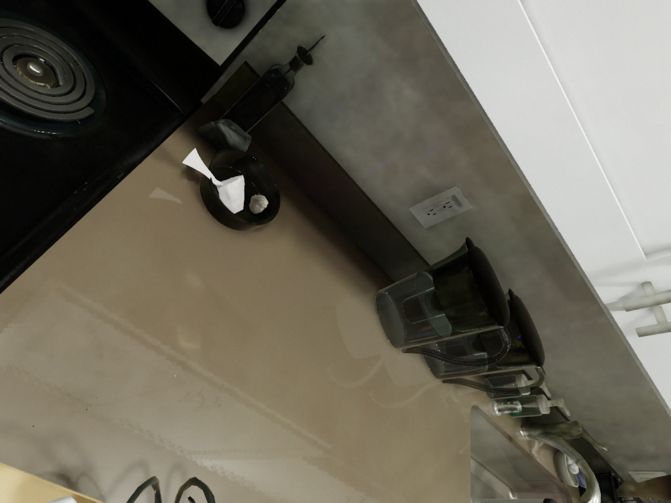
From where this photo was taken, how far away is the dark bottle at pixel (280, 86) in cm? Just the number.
62.4
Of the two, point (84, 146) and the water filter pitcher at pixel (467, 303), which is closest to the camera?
point (84, 146)
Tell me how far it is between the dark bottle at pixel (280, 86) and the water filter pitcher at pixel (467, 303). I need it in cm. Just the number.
52.6
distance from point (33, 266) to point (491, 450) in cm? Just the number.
138.7
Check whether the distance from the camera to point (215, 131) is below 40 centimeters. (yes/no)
no
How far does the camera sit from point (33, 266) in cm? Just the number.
43.0
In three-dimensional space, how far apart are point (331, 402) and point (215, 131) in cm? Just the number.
52.5
